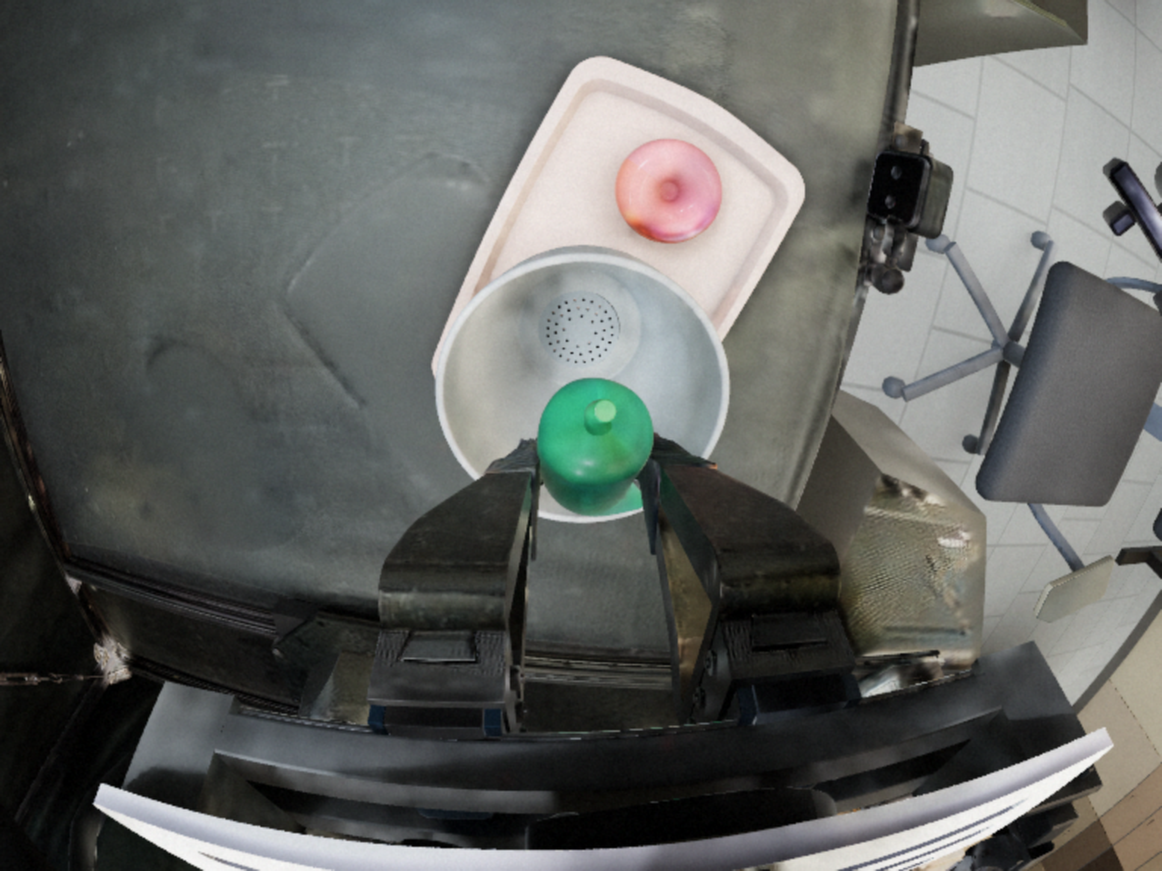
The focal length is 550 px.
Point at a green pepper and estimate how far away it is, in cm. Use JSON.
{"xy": [601, 413], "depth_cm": 11.3}
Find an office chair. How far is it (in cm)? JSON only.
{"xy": [1091, 442], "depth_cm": 73.9}
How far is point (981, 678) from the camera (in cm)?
6.6
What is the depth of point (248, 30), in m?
0.228
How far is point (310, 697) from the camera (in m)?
0.378
